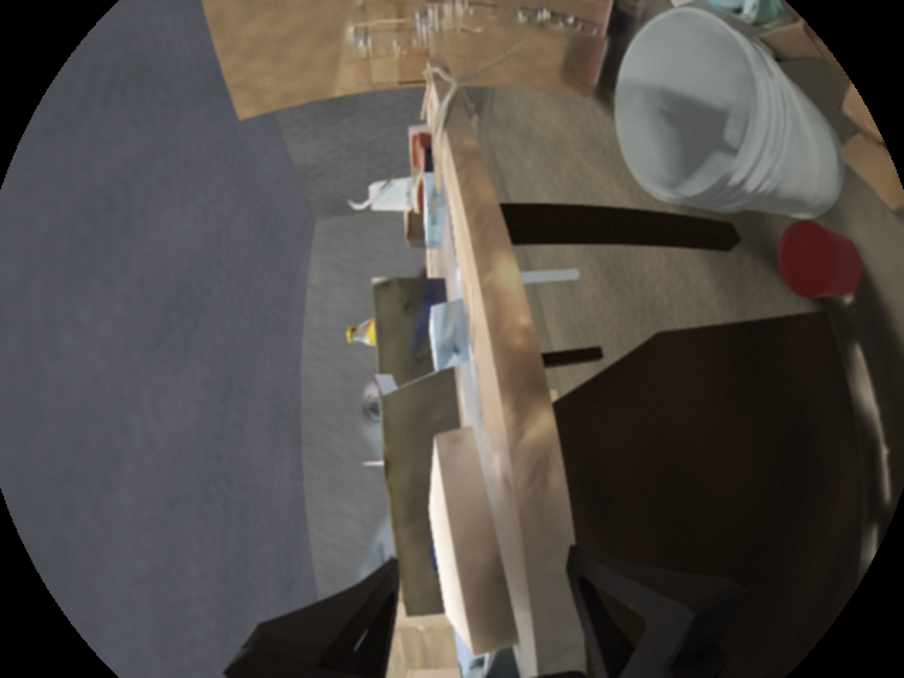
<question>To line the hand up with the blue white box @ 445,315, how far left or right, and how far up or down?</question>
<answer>1.9 cm to the left, 10.9 cm up</answer>
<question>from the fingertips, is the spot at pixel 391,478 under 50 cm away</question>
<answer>yes</answer>
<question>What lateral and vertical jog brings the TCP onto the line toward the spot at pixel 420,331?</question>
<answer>5.3 cm to the left, 9.8 cm up</answer>
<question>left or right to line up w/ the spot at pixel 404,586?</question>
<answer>left</answer>
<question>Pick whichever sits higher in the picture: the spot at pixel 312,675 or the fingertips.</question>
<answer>the fingertips</answer>
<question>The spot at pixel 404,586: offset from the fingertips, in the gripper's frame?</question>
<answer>7.8 cm to the left, 24.6 cm down, 23.8 cm forward</answer>
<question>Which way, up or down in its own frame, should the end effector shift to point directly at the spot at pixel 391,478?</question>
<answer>down</answer>
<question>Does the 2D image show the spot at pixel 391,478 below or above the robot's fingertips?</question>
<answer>above</answer>
